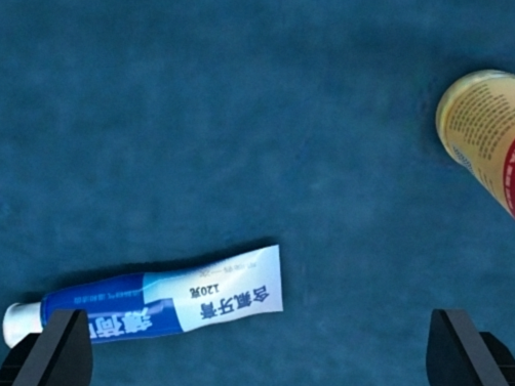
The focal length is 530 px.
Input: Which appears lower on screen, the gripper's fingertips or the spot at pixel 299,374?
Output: The spot at pixel 299,374
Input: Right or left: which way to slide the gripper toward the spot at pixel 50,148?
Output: Left
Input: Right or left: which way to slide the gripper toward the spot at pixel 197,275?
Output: Left
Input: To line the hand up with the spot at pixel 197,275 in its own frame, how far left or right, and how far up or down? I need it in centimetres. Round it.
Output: 4cm to the left and 12cm down
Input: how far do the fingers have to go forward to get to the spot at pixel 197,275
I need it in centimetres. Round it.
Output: Approximately 19cm
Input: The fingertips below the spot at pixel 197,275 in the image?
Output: Yep
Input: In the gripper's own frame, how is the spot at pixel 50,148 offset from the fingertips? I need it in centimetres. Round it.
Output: 14cm to the left, 4cm down and 21cm forward
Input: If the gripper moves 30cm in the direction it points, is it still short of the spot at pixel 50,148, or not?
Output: Nope
